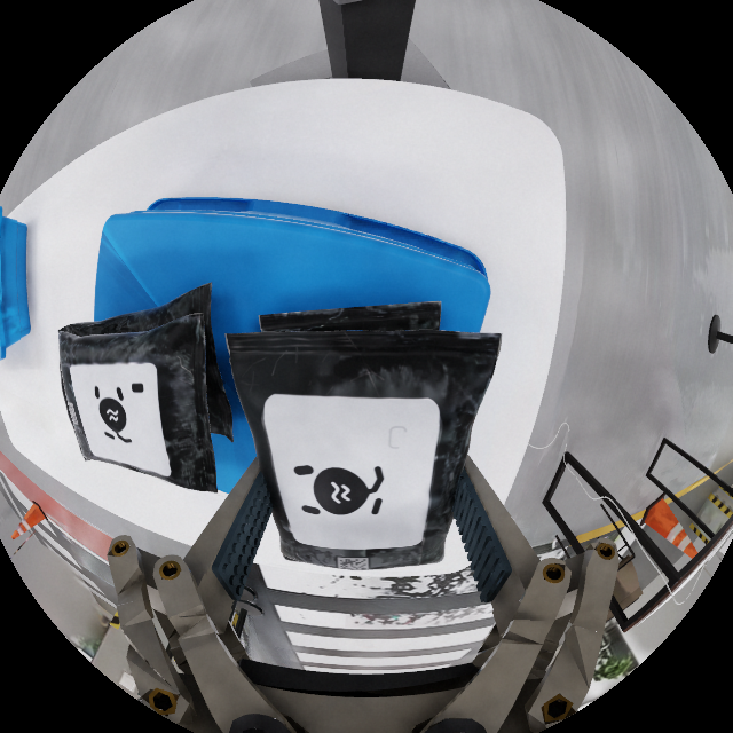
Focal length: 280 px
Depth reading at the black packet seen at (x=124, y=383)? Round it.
10 centimeters

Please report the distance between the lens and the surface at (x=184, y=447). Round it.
11 centimeters

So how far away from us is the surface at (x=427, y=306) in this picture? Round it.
12 centimeters

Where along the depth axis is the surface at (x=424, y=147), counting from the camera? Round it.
18 centimeters

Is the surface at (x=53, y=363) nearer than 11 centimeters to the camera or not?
no

